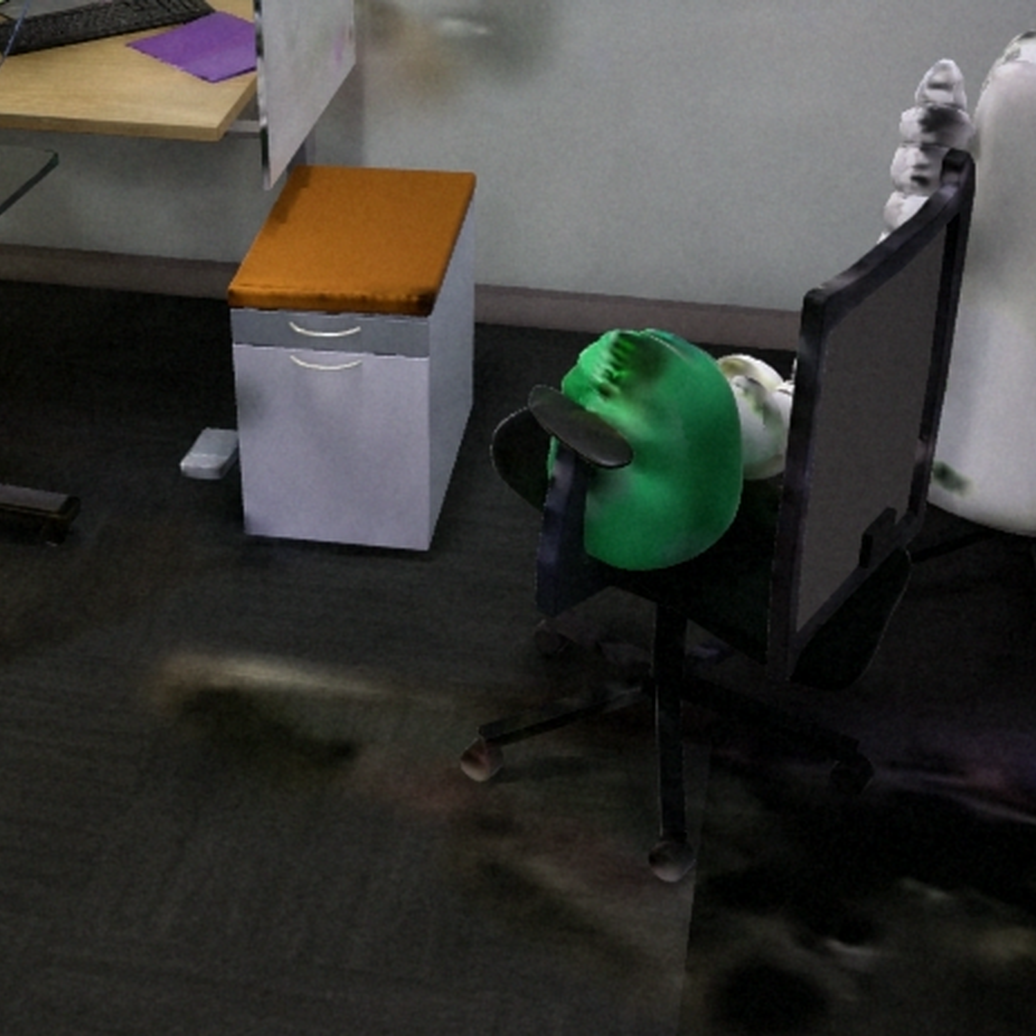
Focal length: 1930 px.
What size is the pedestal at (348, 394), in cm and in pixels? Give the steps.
Actual size ≈ 73.5 cm
Edges: (344, 543), (355, 168)
Size in the image = √((355 − 344)² + (543 − 168)²) = 375 px
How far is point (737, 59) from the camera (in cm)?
388.1
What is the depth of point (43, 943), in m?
2.76
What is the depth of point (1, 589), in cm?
350.3
